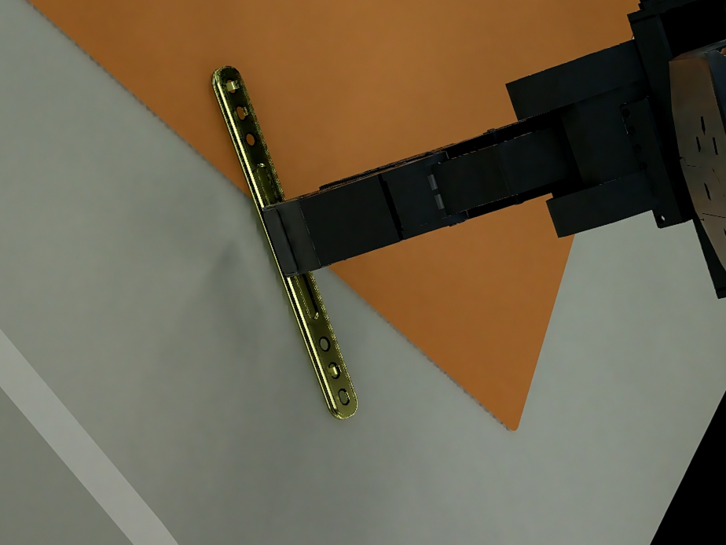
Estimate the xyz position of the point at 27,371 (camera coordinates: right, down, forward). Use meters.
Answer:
(-0.082, 0.024, 0.729)

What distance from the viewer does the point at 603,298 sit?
124.8cm

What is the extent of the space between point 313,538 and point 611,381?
0.201 m

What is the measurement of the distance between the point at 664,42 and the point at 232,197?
216 mm

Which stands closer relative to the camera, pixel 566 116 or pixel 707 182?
pixel 707 182

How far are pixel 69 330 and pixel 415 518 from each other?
175 mm

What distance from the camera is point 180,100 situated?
3.578ft

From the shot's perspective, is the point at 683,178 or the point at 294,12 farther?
the point at 294,12

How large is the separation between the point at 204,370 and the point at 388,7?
200mm

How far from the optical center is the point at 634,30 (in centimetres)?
95.1

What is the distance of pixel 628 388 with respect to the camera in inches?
49.00

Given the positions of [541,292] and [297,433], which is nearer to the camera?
[297,433]

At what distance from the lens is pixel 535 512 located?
118.0 cm

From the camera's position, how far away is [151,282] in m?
1.058

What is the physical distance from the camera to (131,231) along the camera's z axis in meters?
1.058

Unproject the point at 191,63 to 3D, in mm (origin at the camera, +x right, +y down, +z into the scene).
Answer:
(-63, -77, 1100)

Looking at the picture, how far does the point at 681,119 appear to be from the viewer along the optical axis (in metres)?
0.868

